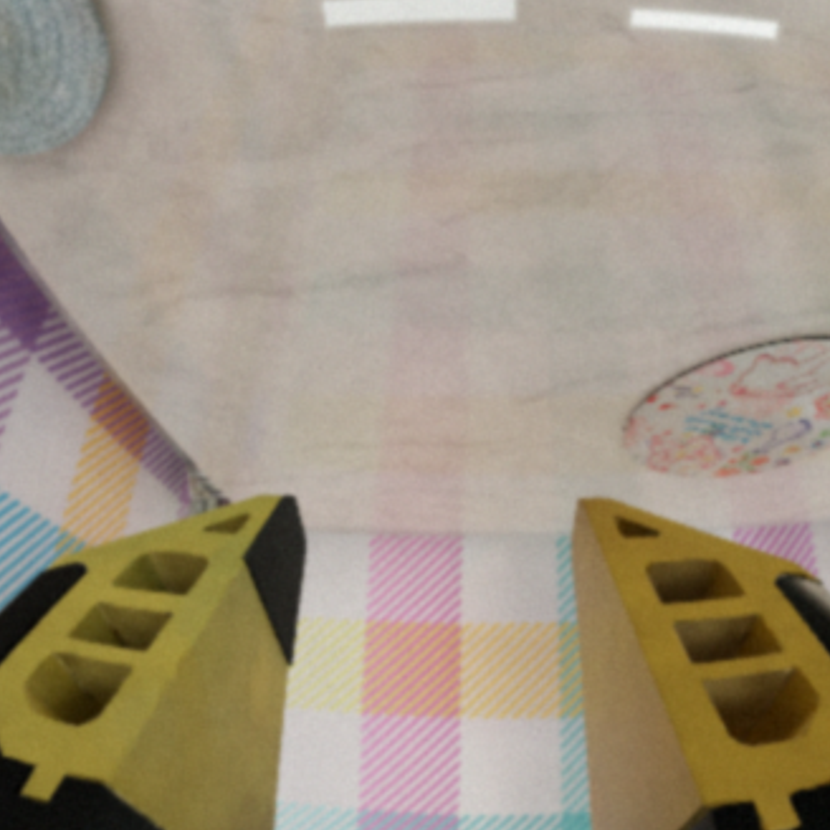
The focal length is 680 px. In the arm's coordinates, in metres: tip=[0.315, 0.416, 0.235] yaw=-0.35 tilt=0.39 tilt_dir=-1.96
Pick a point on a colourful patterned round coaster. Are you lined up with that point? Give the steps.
Colourful patterned round coaster: at (709, 423)
Where the gripper would land: (460, 21)
Error right in the image ~ 0.149 m
Error up in the image ~ -0.256 m
Image right, in the arm's axes = (cos(yaw), sin(yaw)) = (cos(-0.35), sin(-0.35)) = (0.939, -0.343)
Image up, in the arm's axes = (-sin(yaw), cos(yaw)) = (0.343, 0.939)
Move = error right * image right + error up * image up = 0.149 * (0.939, -0.343) + (-0.256) * (0.343, 0.939) = (0.052, -0.291) m
Target = tip + move = (0.315, 0.416) + (0.052, -0.291) = (0.367, 0.125) m
Length of the move = sqrt(0.052**2 + (-0.291)**2) = 0.296 m
Lined up (within 0.02 m)? 0.296 >= 0.02, so no
